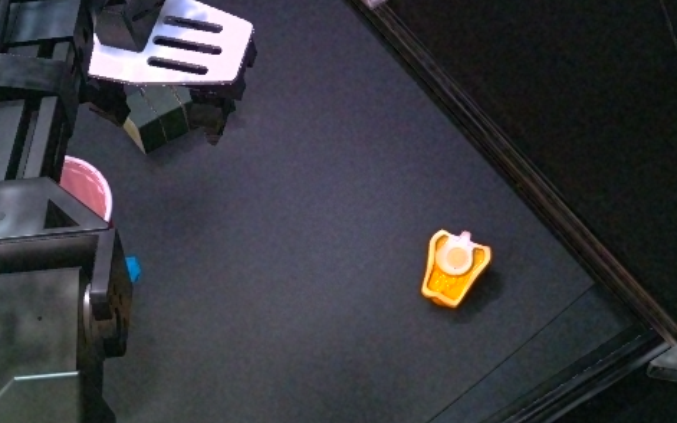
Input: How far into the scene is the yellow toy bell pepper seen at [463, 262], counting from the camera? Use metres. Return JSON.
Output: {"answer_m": 0.893}
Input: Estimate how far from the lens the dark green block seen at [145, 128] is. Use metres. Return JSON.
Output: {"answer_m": 0.969}
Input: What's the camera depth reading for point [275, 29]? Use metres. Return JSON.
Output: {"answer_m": 1.067}
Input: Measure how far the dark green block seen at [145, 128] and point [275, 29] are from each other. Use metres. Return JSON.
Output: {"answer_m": 0.173}
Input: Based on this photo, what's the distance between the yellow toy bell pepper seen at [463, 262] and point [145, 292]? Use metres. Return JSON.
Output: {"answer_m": 0.253}
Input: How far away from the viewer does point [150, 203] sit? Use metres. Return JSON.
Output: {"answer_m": 0.967}
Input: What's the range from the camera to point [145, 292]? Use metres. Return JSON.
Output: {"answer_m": 0.920}
